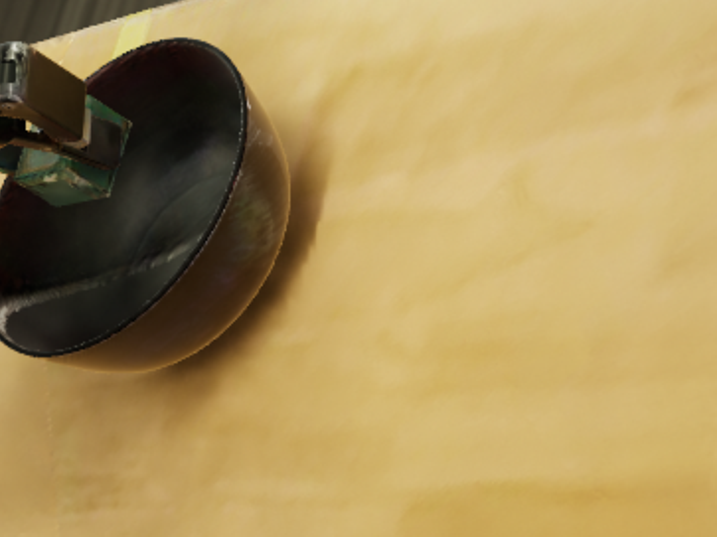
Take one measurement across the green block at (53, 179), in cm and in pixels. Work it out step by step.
Physical size ≈ 4.7 cm
Edges: (15, 170), (110, 193)
Size in the image = sqrt((110 - 15)^2 + (193 - 170)^2) = 98 px
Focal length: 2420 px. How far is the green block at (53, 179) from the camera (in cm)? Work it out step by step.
Distance from the camera = focal length * physical size / size in the image = 2420 * 4.7 / 98 = 116.1 cm
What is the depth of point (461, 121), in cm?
107.1
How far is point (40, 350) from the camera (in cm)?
112.7
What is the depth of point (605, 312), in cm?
94.9
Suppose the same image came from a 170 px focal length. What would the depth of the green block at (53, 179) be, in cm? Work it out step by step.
Distance from the camera = focal length * physical size / size in the image = 170 * 4.7 / 98 = 8.2 cm
